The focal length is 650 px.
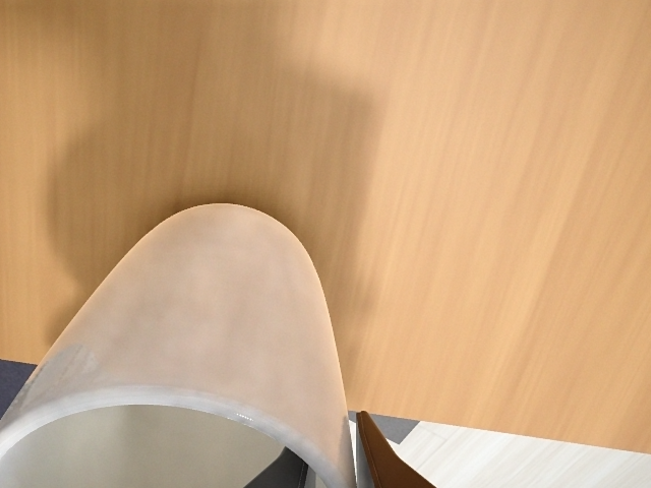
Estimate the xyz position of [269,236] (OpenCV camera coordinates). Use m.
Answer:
(-0.017, -0.002, 0.193)

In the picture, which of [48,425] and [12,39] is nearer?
[48,425]

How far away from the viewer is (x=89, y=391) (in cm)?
11.8

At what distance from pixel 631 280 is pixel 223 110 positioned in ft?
0.515

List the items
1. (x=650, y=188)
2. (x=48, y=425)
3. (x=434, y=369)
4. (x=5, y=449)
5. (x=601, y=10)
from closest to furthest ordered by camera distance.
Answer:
1. (x=5, y=449)
2. (x=48, y=425)
3. (x=601, y=10)
4. (x=650, y=188)
5. (x=434, y=369)

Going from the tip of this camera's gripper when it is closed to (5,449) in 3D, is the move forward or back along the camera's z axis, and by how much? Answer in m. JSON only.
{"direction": "back", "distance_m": 0.042}

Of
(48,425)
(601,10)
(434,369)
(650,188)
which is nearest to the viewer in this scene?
(48,425)

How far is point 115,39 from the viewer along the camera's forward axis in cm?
19.7

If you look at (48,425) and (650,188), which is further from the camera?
(650,188)

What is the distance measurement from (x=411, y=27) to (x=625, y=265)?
0.116 meters

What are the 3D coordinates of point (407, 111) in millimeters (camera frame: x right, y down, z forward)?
(26, -42, 208)

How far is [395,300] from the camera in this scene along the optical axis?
9.48 inches

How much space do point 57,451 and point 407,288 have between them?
0.127 metres

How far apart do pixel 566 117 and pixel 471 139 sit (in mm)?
31

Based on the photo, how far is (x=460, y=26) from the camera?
0.643 feet

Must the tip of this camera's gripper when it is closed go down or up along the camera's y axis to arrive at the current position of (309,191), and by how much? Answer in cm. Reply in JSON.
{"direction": "up", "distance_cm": 6.6}

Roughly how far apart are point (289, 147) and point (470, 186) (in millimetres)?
62

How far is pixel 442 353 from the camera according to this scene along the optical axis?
252 millimetres

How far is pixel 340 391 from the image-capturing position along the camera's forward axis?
0.157 m

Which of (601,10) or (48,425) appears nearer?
(48,425)

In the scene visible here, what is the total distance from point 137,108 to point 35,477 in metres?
0.111

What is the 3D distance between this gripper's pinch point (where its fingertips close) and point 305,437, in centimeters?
4.3

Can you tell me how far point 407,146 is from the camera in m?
0.213

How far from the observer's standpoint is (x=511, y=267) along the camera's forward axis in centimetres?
23.5

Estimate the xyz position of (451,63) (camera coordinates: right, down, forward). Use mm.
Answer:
(39, -56, 201)

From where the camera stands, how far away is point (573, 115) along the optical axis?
20.9 centimetres

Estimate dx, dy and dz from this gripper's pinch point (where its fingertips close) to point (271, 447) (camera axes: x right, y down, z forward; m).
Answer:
(-0.020, 0.014, 0.032)
